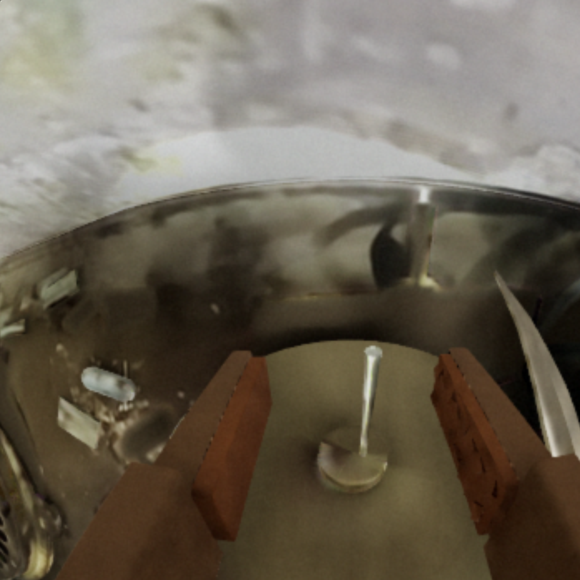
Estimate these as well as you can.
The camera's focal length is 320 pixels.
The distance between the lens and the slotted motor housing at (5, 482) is 10 cm.
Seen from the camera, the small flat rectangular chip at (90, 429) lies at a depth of 12 cm.
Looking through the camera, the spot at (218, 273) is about 13 cm away.
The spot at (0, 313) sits 14 cm from the camera.
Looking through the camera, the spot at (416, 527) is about 5 cm away.
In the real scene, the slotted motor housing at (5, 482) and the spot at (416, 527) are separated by 19 cm, point to point.
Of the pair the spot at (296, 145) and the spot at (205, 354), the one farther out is the spot at (205, 354).
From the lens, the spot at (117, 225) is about 13 cm away.
